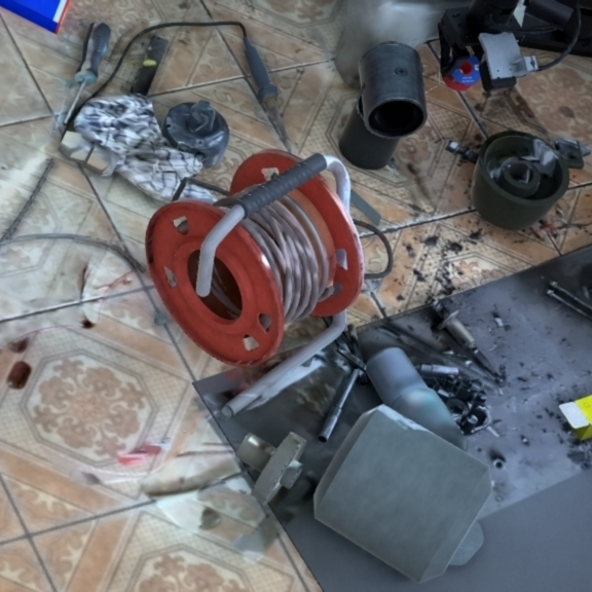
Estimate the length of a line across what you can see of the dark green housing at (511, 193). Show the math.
Actual size ≈ 13.9 cm
Opposite edges: (506, 229), (520, 131)
Size in pixels = √((520 − 506)² + (229 − 131)²) = 99 px
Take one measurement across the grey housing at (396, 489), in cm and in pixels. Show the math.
Actual size ≈ 18.3 cm
Opposite edges: (336, 453), (467, 532)
Size in pixels = √((467 − 336)² + (532 − 453)²) = 153 px
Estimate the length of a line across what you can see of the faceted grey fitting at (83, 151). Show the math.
Actual size ≈ 7.9 cm
Opposite edges: (61, 140), (114, 166)
Size in pixels = √((114 − 61)² + (166 − 140)²) = 59 px
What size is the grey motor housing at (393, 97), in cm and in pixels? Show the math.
Actual size ≈ 13.2 cm
Opposite edges: (388, 41), (397, 138)
Size in pixels = √((397 − 388)² + (138 − 41)²) = 97 px
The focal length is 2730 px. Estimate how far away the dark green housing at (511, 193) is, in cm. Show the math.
Depth = focal length × actual size / size in pixels = 2730 × 13.9 / 99 = 383.3 cm
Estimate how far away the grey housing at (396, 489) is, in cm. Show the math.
Depth = focal length × actual size / size in pixels = 2730 × 18.3 / 153 = 326.5 cm
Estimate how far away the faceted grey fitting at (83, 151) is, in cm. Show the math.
Depth = focal length × actual size / size in pixels = 2730 × 7.9 / 59 = 365.5 cm
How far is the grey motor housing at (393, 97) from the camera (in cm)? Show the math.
Depth = focal length × actual size / size in pixels = 2730 × 13.2 / 97 = 371.5 cm
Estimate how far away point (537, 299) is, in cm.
370.1
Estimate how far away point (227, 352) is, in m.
3.434
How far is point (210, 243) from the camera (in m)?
3.270
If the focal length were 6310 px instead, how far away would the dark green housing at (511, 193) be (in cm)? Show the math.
Depth = focal length × actual size / size in pixels = 6310 × 13.9 / 99 = 885.9 cm
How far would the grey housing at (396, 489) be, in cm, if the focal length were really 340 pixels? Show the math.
Depth = focal length × actual size / size in pixels = 340 × 18.3 / 153 = 40.7 cm
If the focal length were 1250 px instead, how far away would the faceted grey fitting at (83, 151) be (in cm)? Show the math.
Depth = focal length × actual size / size in pixels = 1250 × 7.9 / 59 = 167.4 cm
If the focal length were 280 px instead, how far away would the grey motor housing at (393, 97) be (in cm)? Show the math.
Depth = focal length × actual size / size in pixels = 280 × 13.2 / 97 = 38.1 cm
